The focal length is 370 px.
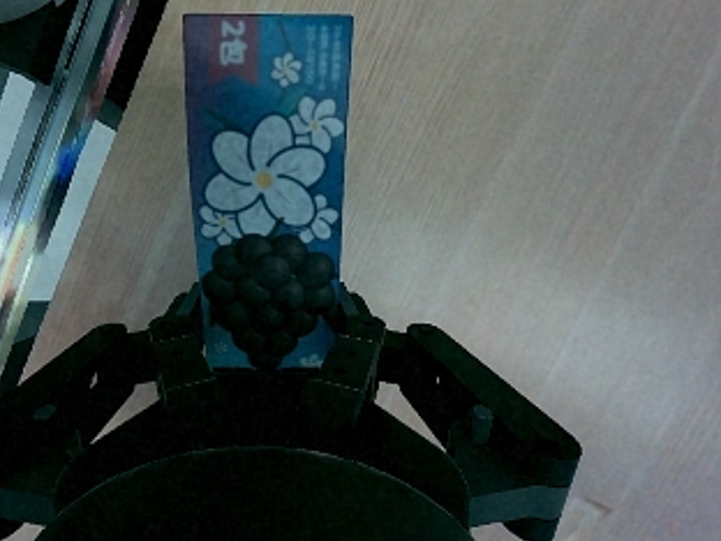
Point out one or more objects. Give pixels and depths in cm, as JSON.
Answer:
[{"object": "blue pack", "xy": [239, 70], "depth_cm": 11.3}]

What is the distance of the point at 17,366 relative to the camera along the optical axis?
0.42 meters

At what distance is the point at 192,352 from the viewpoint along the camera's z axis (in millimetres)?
96

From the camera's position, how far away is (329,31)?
11.7cm

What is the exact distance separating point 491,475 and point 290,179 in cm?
10.0

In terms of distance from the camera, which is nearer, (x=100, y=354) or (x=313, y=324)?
(x=100, y=354)

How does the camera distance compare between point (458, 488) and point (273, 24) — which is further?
point (273, 24)

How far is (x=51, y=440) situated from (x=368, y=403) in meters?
0.08

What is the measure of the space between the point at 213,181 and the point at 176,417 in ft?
0.27

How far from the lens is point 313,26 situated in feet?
0.38

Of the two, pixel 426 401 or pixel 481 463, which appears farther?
pixel 426 401

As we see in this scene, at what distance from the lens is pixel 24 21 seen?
0.592ft

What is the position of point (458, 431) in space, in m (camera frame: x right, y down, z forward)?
(0.021, 0.040, 0.102)

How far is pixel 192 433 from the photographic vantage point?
68 mm

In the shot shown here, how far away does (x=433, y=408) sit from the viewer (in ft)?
0.42

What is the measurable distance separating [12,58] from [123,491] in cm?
28.1

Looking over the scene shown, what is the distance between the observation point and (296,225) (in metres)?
0.13

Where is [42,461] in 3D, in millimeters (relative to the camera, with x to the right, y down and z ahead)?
(-72, 43, 70)
